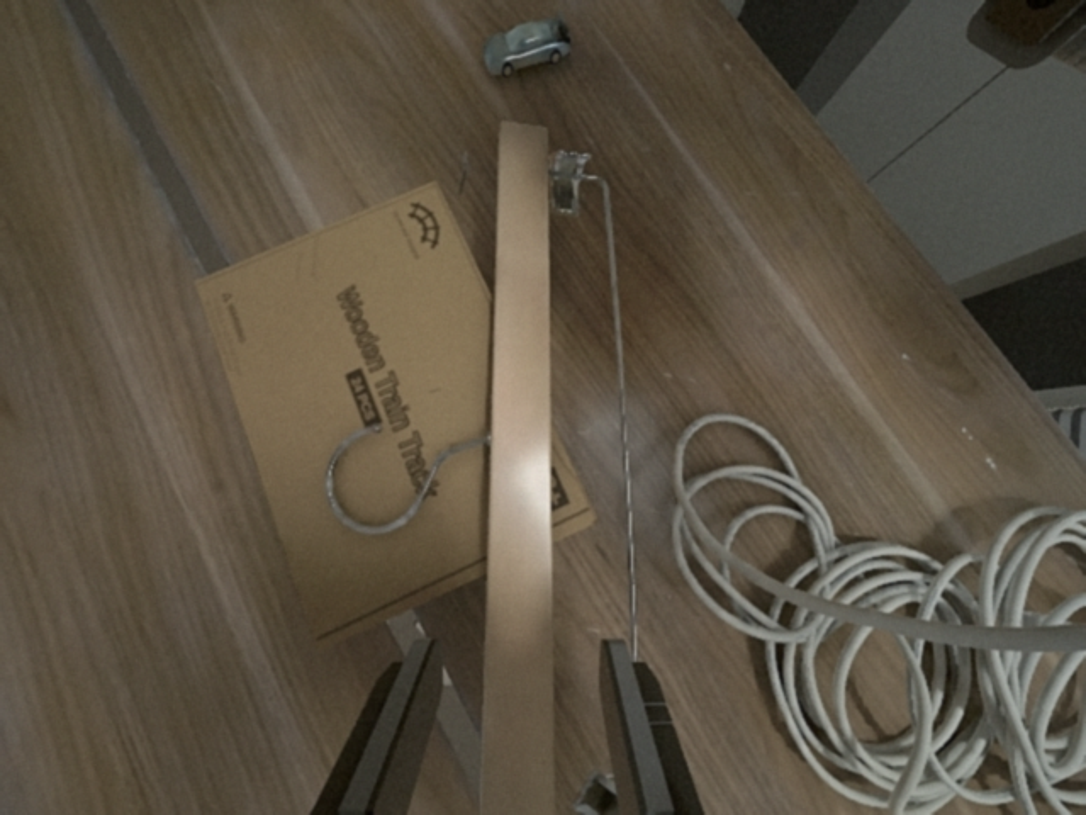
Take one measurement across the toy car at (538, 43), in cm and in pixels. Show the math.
Physical span: about 7.1 cm
Opposite edges: (485, 63), (569, 33)
Span in pixels = sqrt((569 - 485)^2 + (63 - 33)^2) = 89 px
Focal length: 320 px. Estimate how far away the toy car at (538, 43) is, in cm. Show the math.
Distance from the camera = focal length * physical span / span in pixels = 320 * 7.1 / 89 = 25.5 cm
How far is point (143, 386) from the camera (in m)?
0.230
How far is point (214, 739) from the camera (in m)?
0.201
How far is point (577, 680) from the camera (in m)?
0.206
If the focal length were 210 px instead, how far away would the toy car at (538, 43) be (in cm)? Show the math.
Distance from the camera = focal length * physical span / span in pixels = 210 * 7.1 / 89 = 16.8 cm
